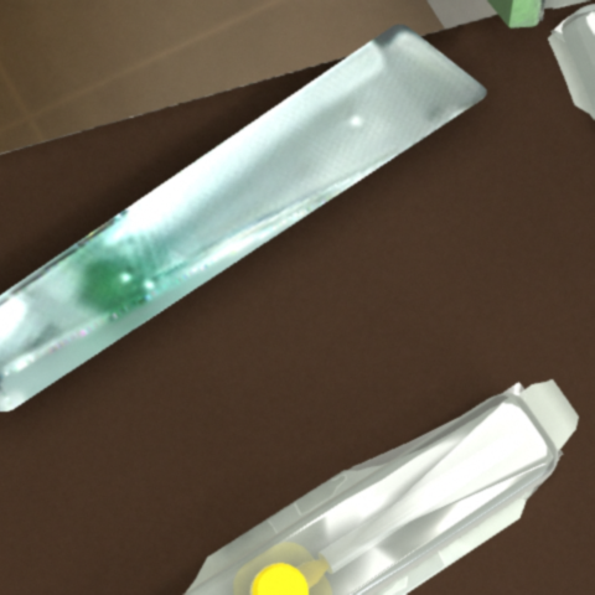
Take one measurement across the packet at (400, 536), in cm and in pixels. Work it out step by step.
Actual size ≈ 3.0 cm
Edge pixels: (355, 465), (427, 578)
Apparent size = √((427 - 355)² + (578 - 465)²) = 134 px
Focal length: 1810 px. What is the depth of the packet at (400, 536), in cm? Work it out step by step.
Distance from the camera = focal length × actual size / apparent size = 1810 × 3.0 / 134 = 40.5 cm
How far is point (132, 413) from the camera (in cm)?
41.4
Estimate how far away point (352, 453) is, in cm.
41.9
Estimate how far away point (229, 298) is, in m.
0.426
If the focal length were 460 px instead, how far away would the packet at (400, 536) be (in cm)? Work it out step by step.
Distance from the camera = focal length × actual size / apparent size = 460 × 3.0 / 134 = 10.3 cm
